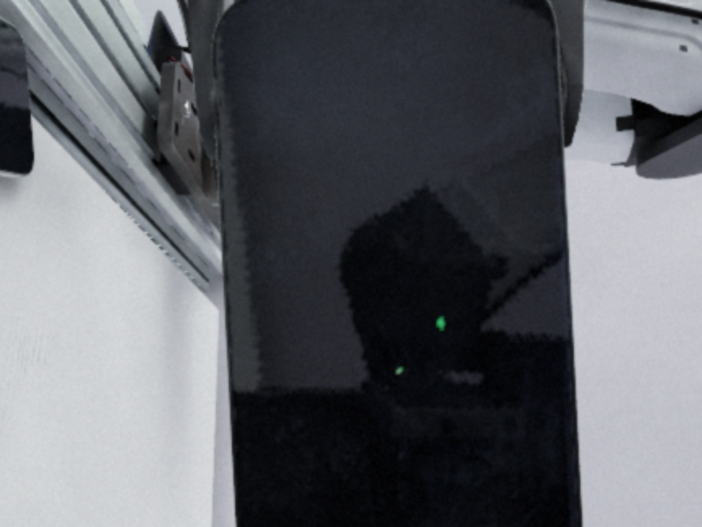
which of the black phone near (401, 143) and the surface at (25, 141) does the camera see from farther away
The surface at (25, 141)
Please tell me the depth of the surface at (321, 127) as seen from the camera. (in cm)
13.5 cm
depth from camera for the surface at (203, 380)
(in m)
0.629 m
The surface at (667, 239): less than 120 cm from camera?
Yes
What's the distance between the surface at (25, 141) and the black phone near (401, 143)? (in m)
0.257 m
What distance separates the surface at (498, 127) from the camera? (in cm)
13.2 cm
